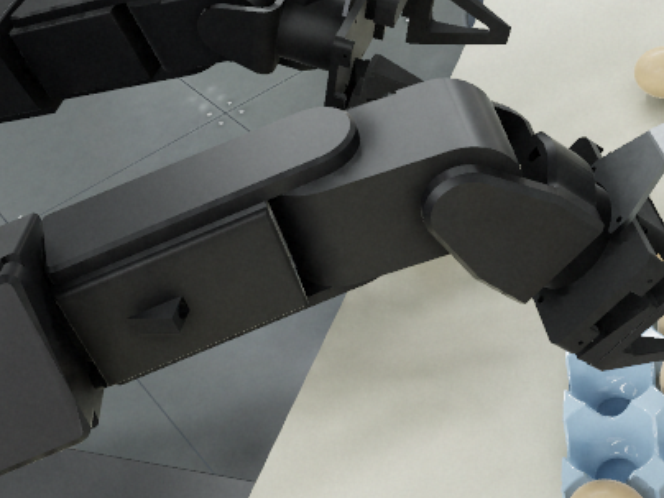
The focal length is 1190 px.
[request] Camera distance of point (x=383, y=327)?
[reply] about 788 mm
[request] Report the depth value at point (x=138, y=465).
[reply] about 1438 mm
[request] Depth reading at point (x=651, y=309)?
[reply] about 557 mm
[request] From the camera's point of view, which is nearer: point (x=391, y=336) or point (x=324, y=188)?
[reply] point (x=324, y=188)
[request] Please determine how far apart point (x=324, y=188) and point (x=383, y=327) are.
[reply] about 287 mm
